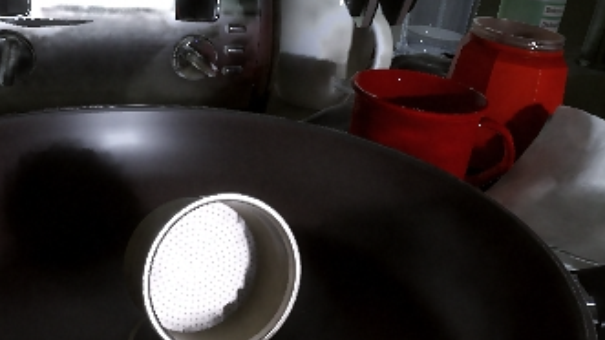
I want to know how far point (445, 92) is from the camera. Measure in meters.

In this image, the depth of point (445, 92) is roughly 0.465 m.

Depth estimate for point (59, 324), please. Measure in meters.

The distance from the camera to point (59, 324) is 0.301 m.

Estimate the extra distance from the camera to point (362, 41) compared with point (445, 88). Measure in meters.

Seen from the camera, point (362, 41) lies further off than point (445, 88) by about 0.124 m.

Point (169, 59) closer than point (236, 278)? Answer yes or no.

No.

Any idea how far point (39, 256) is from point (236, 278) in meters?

Measured point to point, point (39, 256) and point (236, 278) are 0.108 m apart.

